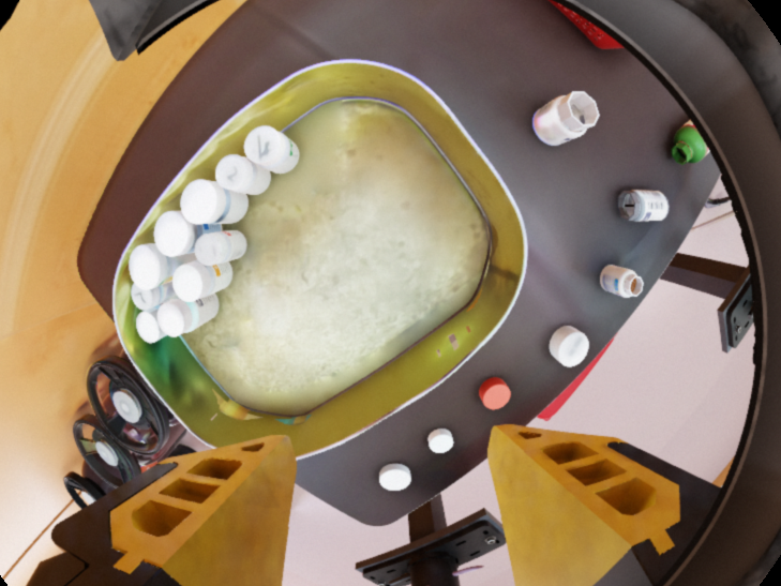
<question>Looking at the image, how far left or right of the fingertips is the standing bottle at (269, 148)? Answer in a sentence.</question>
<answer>The left/right gap between the gripper fingers and the standing bottle at (269, 148) measures 3.0 inches left.</answer>
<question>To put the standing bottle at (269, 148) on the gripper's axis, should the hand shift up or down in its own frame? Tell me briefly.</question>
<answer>Move up.</answer>
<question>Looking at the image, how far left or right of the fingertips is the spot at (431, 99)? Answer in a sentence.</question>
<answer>The left/right gap between the gripper fingers and the spot at (431, 99) measures 1.1 inches right.</answer>
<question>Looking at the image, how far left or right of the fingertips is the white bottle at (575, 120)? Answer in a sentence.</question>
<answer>The left/right gap between the gripper fingers and the white bottle at (575, 120) measures 5.4 inches right.</answer>
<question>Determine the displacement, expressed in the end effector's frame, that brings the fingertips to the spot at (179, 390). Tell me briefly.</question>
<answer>Go 7.0 inches left, 3.2 inches down and 5.1 inches forward.</answer>
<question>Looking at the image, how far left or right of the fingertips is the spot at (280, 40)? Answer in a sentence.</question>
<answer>The left/right gap between the gripper fingers and the spot at (280, 40) measures 3.6 inches left.</answer>
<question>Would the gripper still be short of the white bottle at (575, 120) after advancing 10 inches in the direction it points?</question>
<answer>no</answer>
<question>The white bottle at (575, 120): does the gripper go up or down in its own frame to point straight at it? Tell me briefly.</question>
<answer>Move up.</answer>
